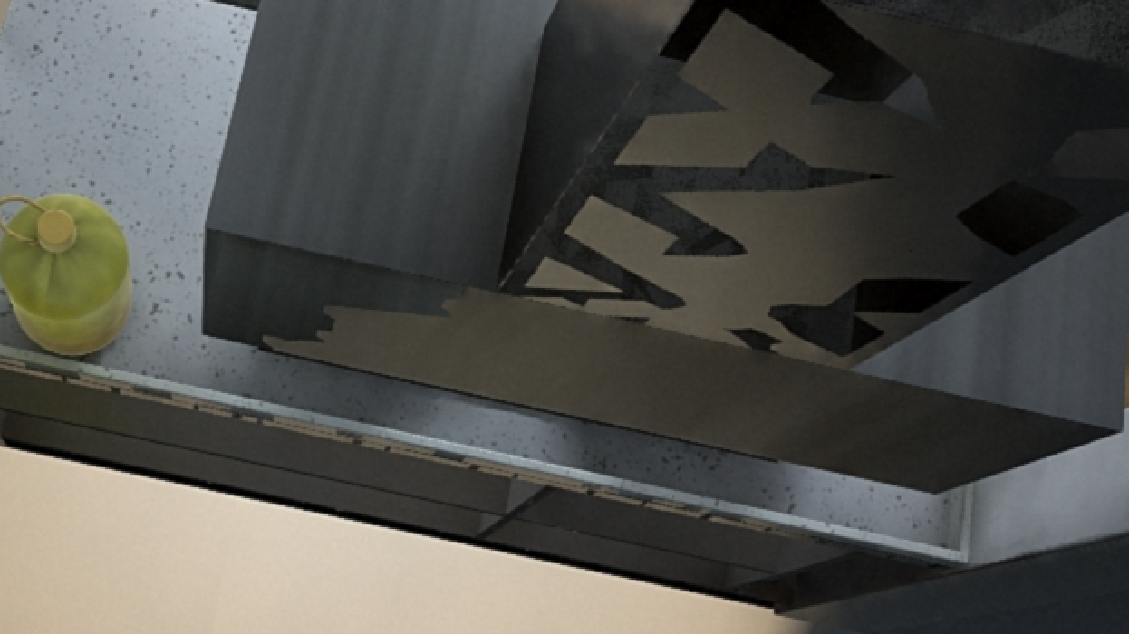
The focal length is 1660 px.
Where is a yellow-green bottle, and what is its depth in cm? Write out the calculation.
Position in the image: (73, 294)
Opposite edges: (0, 278), (130, 269)
Apparent size = √((130 - 0)² + (278 - 269)²) = 130 px
Actual size ≈ 16.4 cm
Distance = focal length × actual size / apparent size = 1660 × 16.4 / 130 = 209.4 cm
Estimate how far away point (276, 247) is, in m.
1.995
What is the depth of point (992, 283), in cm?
129.3
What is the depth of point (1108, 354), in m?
1.634
